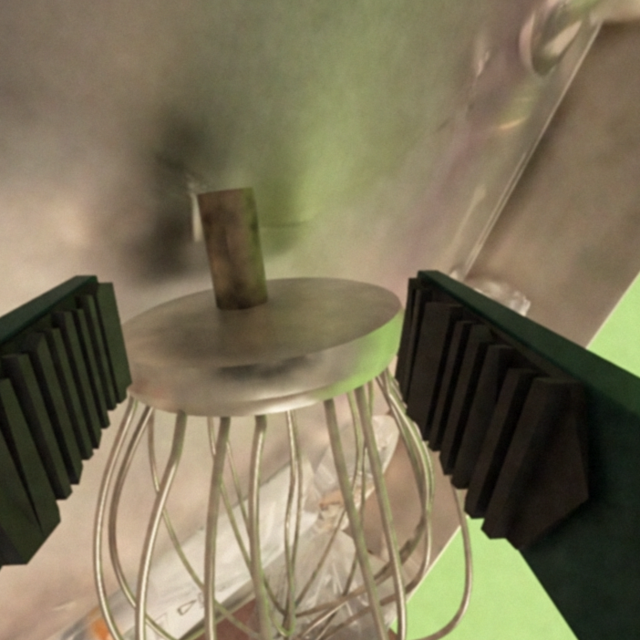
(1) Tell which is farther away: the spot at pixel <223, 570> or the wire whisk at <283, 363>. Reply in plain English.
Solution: Of the spot at pixel <223, 570> and the wire whisk at <283, 363>, the camera is farther from the spot at pixel <223, 570>.
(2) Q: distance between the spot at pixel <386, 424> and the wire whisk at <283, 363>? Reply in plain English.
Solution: Measured point to point, the spot at pixel <386, 424> and the wire whisk at <283, 363> are 37.1 centimetres apart.
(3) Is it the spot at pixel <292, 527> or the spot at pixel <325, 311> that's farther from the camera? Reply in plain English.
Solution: Between the spot at pixel <292, 527> and the spot at pixel <325, 311>, the more distant from the lens is the spot at pixel <292, 527>.
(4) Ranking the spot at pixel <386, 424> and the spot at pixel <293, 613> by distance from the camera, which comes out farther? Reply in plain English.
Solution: Seen from the camera, of the spot at pixel <386, 424> and the spot at pixel <293, 613> the further one is the spot at pixel <386, 424>.
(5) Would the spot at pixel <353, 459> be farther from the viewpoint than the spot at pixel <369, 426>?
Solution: Yes.
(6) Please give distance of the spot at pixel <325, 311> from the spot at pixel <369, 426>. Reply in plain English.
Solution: The spot at pixel <325, 311> and the spot at pixel <369, 426> sit about 4.5 centimetres from each other.
